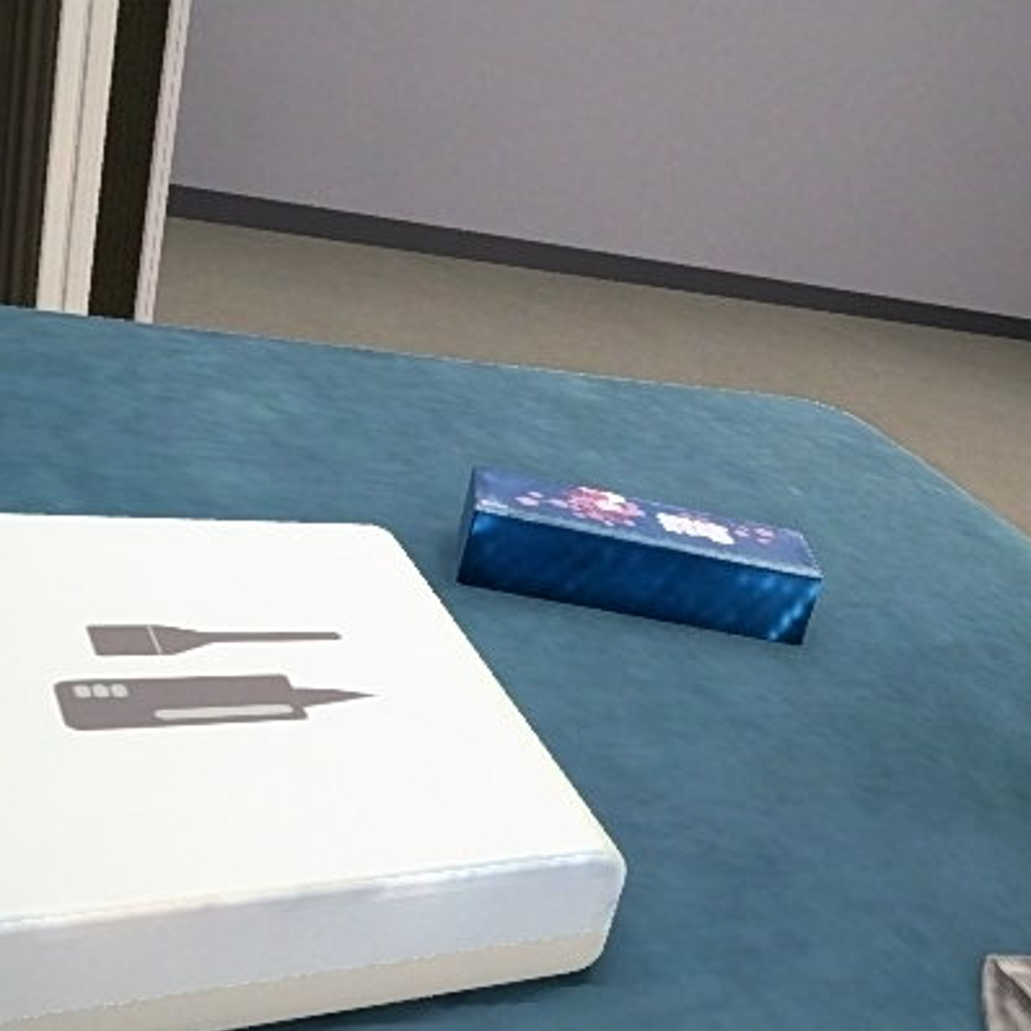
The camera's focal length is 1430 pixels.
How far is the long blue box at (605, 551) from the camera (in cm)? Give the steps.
Physical size: about 16.3 cm
Edge pixels: (461, 523), (818, 594)
Size in the image = sqrt((818 - 461)^2 + (594 - 523)^2) = 364 px
Distance from the camera = focal length * physical size / size in the image = 1430 * 16.3 / 364 = 64.0 cm
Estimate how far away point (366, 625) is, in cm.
46.8
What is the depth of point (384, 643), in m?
0.461
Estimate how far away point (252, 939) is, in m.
0.347
